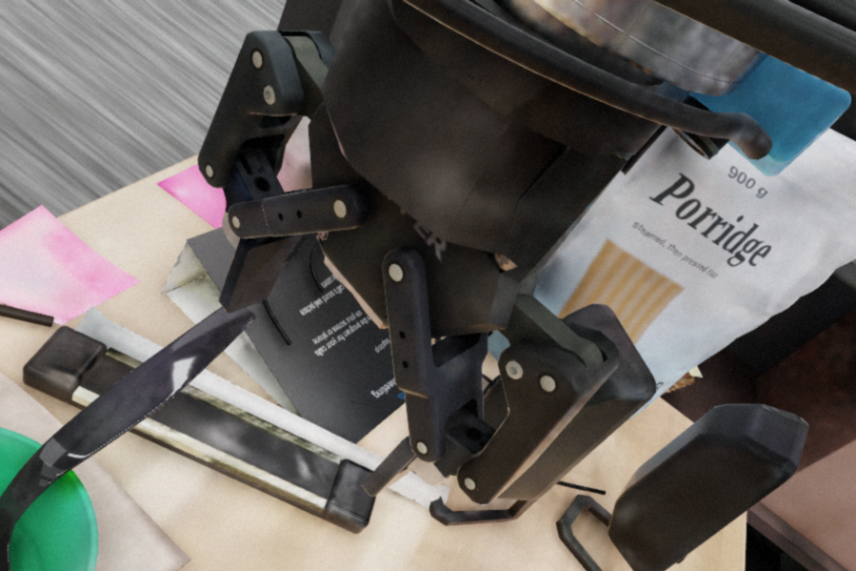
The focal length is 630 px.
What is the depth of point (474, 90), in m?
0.121
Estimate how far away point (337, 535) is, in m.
0.390
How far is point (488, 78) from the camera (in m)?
0.119
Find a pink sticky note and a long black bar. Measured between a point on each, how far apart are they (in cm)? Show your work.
Pink sticky note: pixel (44, 256), depth ~ 40.7 cm
Long black bar: pixel (278, 473), depth ~ 38.1 cm
Offset in the image plane ~ 20.6 cm
Depth offset = 40.7 - 38.1 = 2.6 cm
Straight-line distance = sqrt(offset in the image plane**2 + depth offset**2) = sqrt(20.6**2 + 2.6**2) = 20.8 cm
